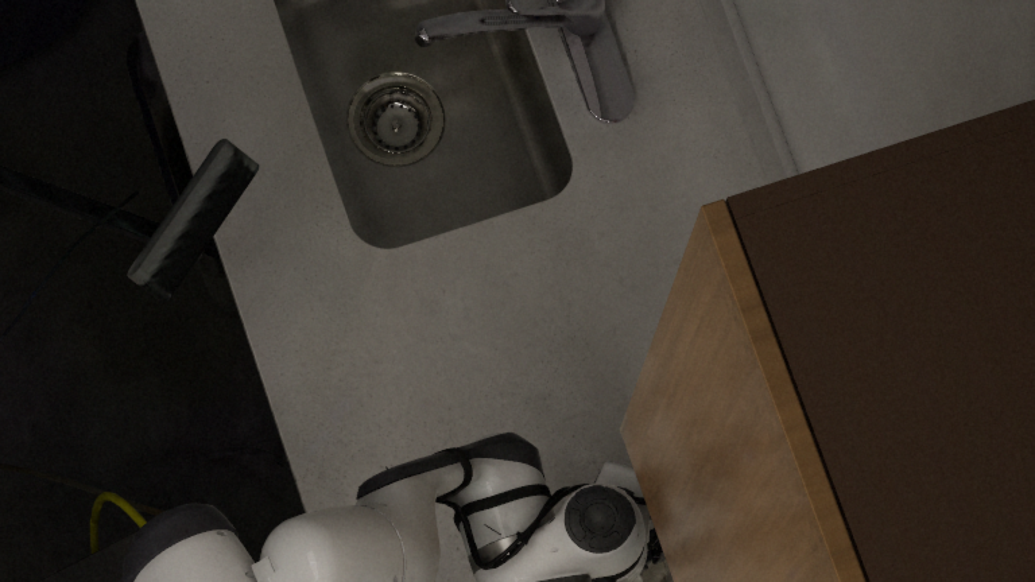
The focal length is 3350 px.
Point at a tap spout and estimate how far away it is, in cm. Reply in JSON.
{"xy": [423, 34], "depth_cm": 370.3}
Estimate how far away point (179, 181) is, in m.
4.690
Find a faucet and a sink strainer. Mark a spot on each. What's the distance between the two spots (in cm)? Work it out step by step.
Faucet: at (599, 73), depth ≈ 384.1 cm
Sink strainer: at (407, 115), depth ≈ 401.9 cm
Difference in the image plane ≈ 22.9 cm
Depth difference = 401.9 − 384.1 = 17.8 cm
Straight-line distance = √(difference in the image plane² + depth difference²) = √(22.9² + 17.8²) = 29.0 cm
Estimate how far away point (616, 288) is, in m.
3.793
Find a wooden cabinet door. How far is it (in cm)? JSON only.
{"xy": [720, 496], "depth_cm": 281.2}
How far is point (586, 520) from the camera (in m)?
3.280
